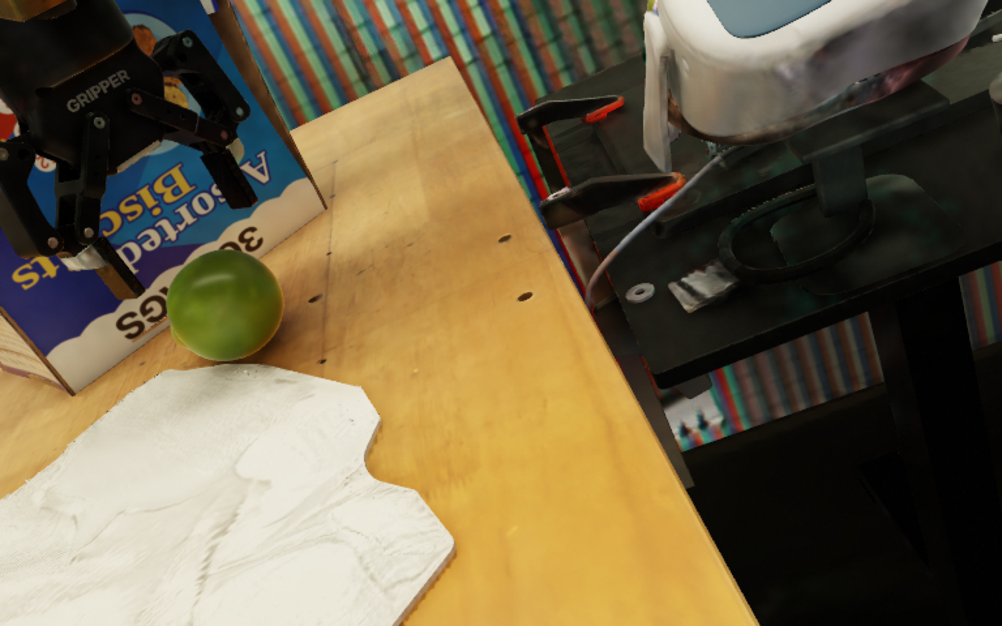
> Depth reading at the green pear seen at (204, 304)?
49.9 cm
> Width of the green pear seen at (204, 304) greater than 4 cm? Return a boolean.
true
